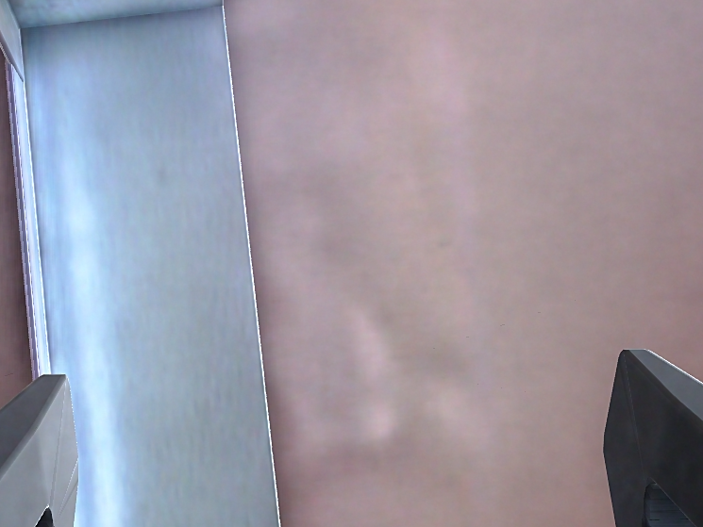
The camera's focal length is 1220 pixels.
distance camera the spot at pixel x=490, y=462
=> 20.2 cm
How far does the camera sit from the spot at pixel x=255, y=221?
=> 20.4 cm
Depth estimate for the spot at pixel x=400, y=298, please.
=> 20.4 cm
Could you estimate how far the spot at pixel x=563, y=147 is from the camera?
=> 20.8 cm
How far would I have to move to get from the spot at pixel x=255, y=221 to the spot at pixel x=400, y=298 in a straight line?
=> 2.7 cm
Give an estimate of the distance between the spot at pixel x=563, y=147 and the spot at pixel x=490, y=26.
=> 2.4 cm
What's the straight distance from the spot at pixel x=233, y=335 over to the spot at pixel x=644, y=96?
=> 8.0 cm
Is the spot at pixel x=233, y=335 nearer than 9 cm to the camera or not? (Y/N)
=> N
